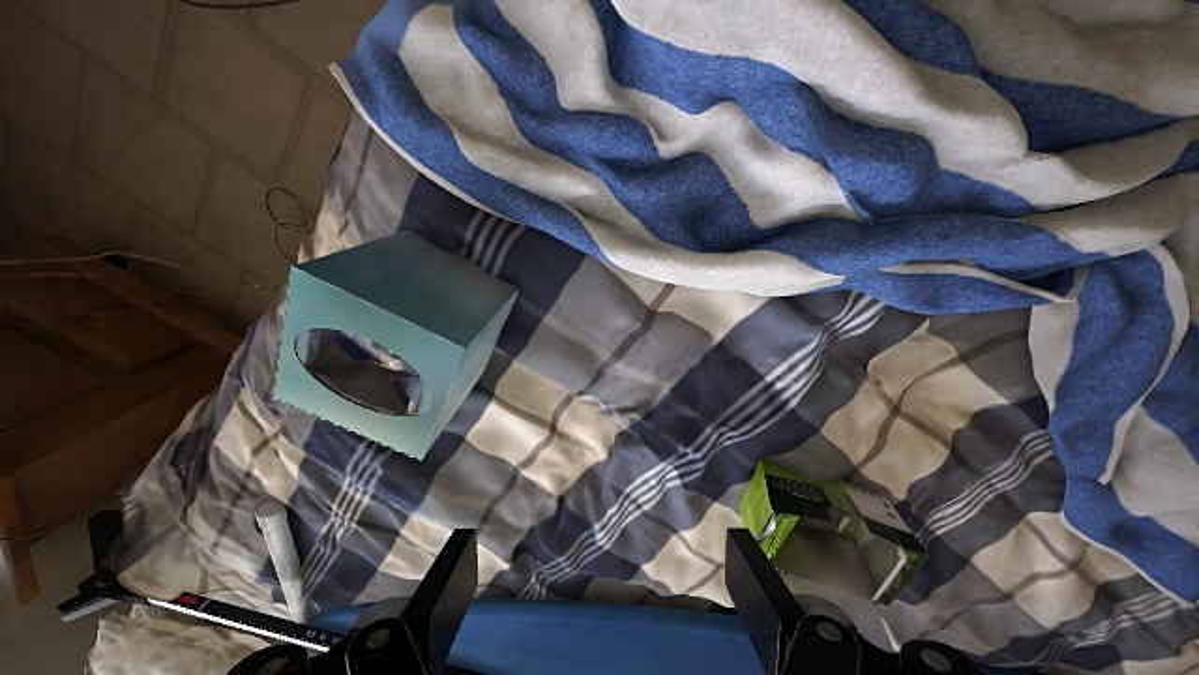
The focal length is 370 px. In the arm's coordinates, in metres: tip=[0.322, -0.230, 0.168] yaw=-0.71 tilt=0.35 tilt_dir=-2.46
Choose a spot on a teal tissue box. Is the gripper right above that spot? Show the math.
Teal tissue box: pixel (426, 334)
Where the gripper would land: (616, 310)
Error right in the picture: about -0.116 m
Error up in the picture: about 0.026 m (as if seen from straight overhead; perspective puts the point's pixel below the landing spot)
Picture right, in the arm's axes = (cos(yaw), sin(yaw)) = (cos(-0.71), sin(-0.71)) = (0.758, -0.652)
Picture up, in the arm's axes = (-sin(yaw), cos(yaw)) = (0.652, 0.758)
Move = error right * picture right + error up * picture up = -0.116 * (0.758, -0.652) + 0.026 * (0.652, 0.758) = (-0.071, 0.095) m
Goal = tip + move = (0.322, -0.230) + (-0.071, 0.095) = (0.251, -0.135) m
Length of the move = sqrt((-0.071)^2 + 0.095^2) = 0.119 m
Lined up (within 0.02 m)? 0.119 >= 0.02, so no
